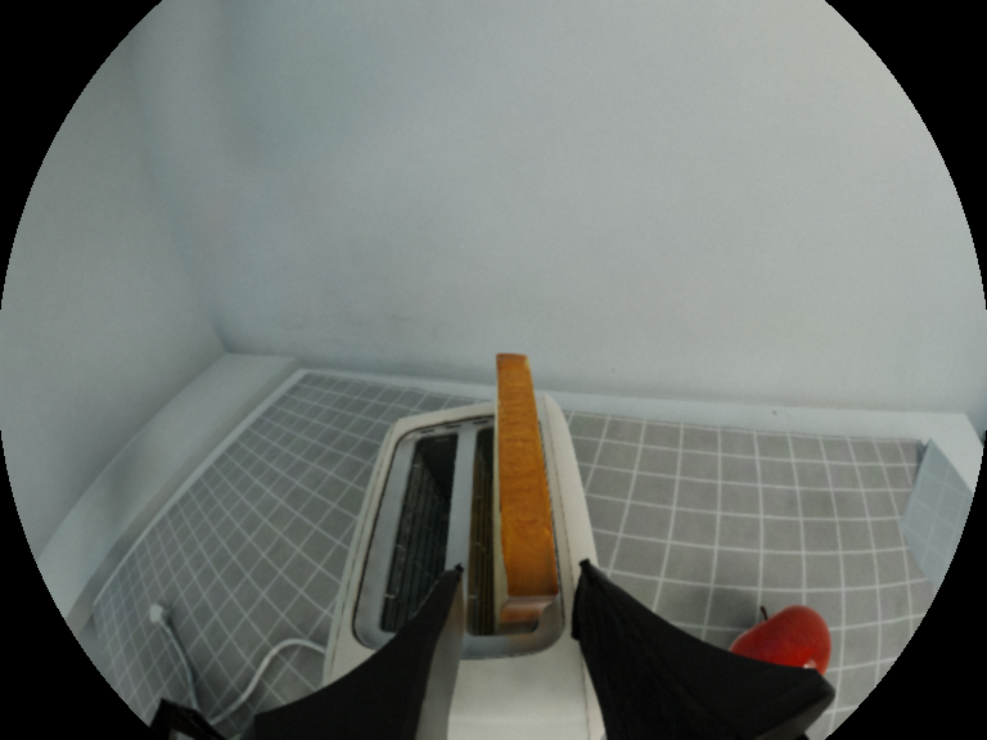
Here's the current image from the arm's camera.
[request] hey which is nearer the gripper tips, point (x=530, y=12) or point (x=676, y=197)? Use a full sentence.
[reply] In the comparison of point (x=530, y=12) and point (x=676, y=197), the gripper's nearest is point (x=676, y=197).
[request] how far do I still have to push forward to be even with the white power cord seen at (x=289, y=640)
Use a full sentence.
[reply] In the pointing direction, the distance still to close between the jaws and the white power cord seen at (x=289, y=640) is 11.7 cm.
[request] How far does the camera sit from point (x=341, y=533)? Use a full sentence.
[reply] Measured from the camera, point (x=341, y=533) is 34.7 cm away.
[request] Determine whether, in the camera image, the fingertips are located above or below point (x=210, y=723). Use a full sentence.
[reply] The fingertips appear above point (x=210, y=723) in the camera image.
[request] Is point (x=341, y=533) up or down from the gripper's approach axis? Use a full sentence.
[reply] In the gripper's own frame, pointing straight at point (x=341, y=533) requires the gripper to move down.
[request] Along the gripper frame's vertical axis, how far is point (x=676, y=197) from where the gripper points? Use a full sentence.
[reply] The TCP, moving up or down in the gripper's own frame to center on point (x=676, y=197), needs to go 22.1 cm up.
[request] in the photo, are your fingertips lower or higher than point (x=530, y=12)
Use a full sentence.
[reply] The fingertips are lower in the photo.
